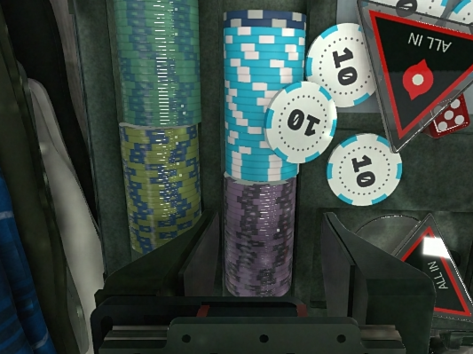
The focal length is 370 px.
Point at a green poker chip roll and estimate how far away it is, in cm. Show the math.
Position in the image: (145, 64)
Endpoints: (119, 63), (199, 61)
Size in pixels = sqrt((199 - 119)^2 + (63 - 61)^2) = 80 px
Physical size ≈ 3.6 cm
Distance = focal length * physical size / size in pixels = 370 * 3.6 / 80 = 16.6 cm
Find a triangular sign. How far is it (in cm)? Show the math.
Position in the image: (439, 69)
Endpoints: (407, 144), (438, 16)
Size in pixels = sqrt((438 - 407)^2 + (144 - 16)^2) = 132 px
Physical size ≈ 5.6 cm
Distance = focal length * physical size / size in pixels = 370 * 5.6 / 132 = 15.7 cm
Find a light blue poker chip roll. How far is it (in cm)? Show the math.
Position in the image: (245, 150)
Endpoints: (264, 9), (264, 181)
Size in pixels = 181 - 9 = 172 px
Physical size ≈ 7.7 cm
Distance = focal length * physical size / size in pixels = 370 * 7.7 / 172 = 16.6 cm
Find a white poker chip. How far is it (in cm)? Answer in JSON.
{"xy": [350, 162], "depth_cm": 19.1}
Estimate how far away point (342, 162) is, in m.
0.191
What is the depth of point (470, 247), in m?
0.217
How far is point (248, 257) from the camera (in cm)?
19.4
